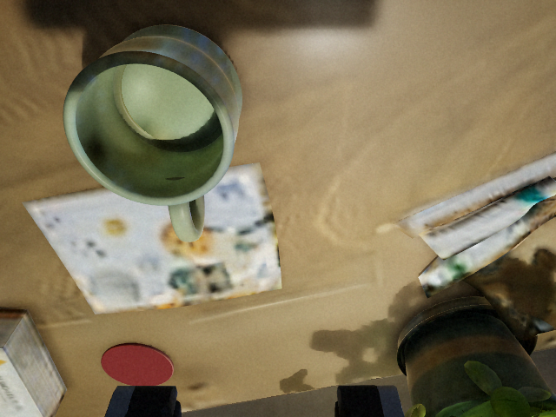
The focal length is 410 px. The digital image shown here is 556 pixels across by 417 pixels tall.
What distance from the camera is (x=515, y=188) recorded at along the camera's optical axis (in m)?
0.36

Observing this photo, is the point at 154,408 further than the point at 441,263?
No

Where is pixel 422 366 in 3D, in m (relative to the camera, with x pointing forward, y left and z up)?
(0.432, -0.151, -0.165)

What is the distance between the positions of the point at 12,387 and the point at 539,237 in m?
0.57

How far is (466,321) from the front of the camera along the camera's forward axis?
0.44 meters

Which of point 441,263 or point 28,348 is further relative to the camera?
point 28,348

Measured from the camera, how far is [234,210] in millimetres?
378

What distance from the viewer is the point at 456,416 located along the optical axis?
37.9 cm

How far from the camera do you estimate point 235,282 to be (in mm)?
432

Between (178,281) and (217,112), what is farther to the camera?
(178,281)

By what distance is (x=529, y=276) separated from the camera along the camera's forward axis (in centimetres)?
40.6

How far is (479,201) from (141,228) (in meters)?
0.31

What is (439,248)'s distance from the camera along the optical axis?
0.40 meters

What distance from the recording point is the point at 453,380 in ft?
1.29

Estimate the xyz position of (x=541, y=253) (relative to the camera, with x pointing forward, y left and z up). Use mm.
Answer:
(394, -251, -43)

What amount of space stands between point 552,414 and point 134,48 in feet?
1.40

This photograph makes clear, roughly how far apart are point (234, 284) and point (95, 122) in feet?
0.73
